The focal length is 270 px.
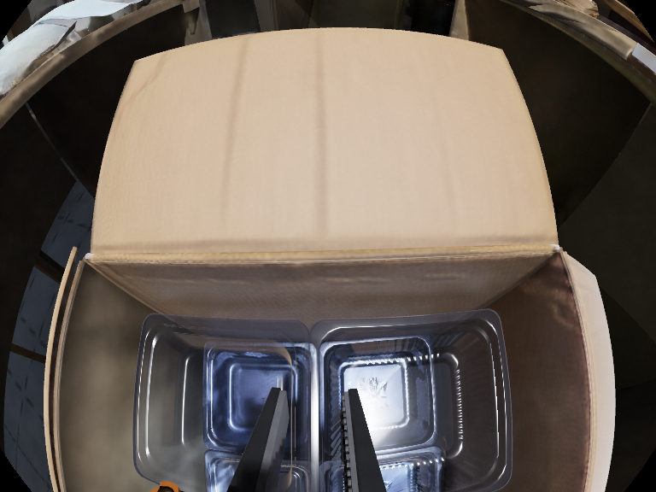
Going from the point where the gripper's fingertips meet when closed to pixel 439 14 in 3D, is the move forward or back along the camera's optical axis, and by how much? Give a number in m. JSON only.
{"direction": "forward", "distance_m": 0.584}

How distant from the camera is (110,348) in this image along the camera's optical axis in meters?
0.11

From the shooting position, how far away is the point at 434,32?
779 millimetres

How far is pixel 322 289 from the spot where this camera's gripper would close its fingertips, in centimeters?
6.1

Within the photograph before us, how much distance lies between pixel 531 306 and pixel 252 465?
14.6cm

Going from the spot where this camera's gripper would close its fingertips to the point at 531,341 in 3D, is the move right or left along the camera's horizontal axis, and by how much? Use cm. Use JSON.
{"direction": "right", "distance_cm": 11.4}

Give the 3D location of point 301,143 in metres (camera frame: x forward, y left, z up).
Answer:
(0.102, 0.011, 0.041)

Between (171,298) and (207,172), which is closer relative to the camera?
(207,172)

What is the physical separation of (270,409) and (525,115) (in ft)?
0.62

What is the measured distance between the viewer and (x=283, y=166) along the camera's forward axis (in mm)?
101

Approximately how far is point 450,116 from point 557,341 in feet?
0.38

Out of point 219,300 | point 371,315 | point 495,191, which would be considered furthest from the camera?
point 371,315

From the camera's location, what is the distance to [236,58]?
0.348 feet

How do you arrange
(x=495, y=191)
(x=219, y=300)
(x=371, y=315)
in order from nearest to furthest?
(x=495, y=191) → (x=219, y=300) → (x=371, y=315)

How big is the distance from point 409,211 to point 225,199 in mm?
73

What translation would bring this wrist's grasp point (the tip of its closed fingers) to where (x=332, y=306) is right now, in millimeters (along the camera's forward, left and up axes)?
(22, -9, 48)

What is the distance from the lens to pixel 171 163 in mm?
101

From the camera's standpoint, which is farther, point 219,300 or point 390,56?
point 219,300

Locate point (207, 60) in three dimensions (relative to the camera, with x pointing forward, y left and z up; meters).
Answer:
(0.106, 0.063, 0.098)

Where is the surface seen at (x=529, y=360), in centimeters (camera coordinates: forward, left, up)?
(10.4, -10.7, -6.1)

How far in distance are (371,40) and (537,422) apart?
216 mm

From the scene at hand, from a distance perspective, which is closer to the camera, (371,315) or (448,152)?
(448,152)

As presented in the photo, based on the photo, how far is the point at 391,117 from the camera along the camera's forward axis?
102mm

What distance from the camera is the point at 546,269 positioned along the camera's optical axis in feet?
0.32

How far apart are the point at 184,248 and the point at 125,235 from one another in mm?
35

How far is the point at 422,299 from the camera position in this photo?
13.2cm

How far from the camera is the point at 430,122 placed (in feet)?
0.33
